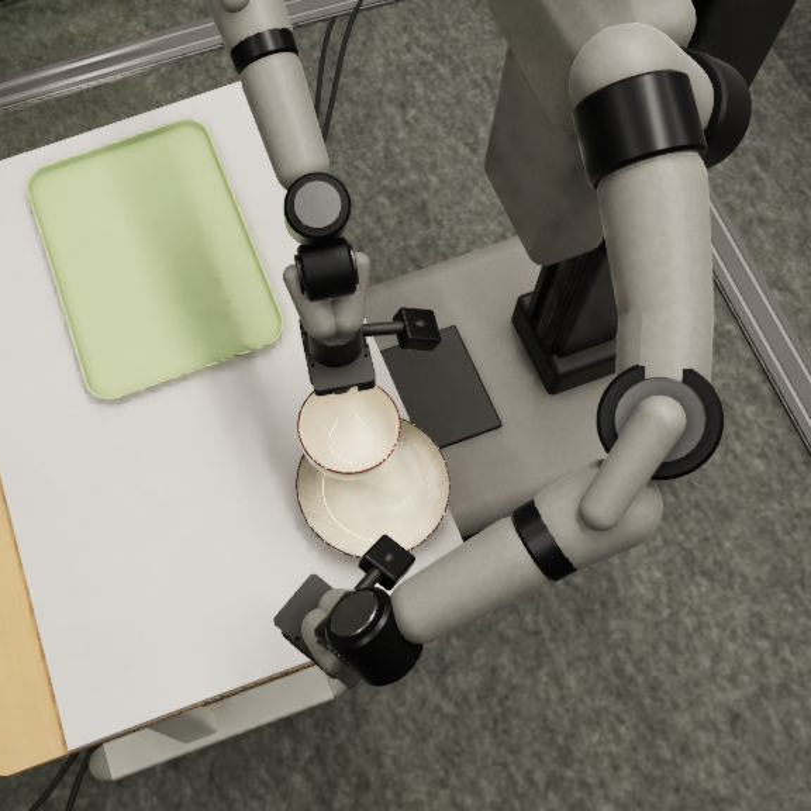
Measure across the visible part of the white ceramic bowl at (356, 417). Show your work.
Real size ≈ 11.5 cm
Opposite edges: (298, 440), (401, 427)
Apparent size = √((401 - 298)² + (440 - 427)²) = 104 px
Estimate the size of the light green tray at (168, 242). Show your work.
Real size ≈ 26.9 cm
Opposite edges: (56, 289), (247, 225)
Apparent size = √((247 - 56)² + (289 - 225)²) = 201 px
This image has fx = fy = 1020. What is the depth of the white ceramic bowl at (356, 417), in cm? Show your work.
Depth = focal length × real size / apparent size = 1020 × 11.5 / 104 = 112.8 cm
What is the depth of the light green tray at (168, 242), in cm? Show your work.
Depth = focal length × real size / apparent size = 1020 × 26.9 / 201 = 136.5 cm
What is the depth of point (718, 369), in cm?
188.9
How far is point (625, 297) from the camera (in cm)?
76.6
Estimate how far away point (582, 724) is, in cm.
167.9
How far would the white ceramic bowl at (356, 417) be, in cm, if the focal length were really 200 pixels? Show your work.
Depth = focal length × real size / apparent size = 200 × 11.5 / 104 = 22.1 cm
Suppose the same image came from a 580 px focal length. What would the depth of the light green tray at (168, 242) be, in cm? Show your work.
Depth = focal length × real size / apparent size = 580 × 26.9 / 201 = 77.6 cm
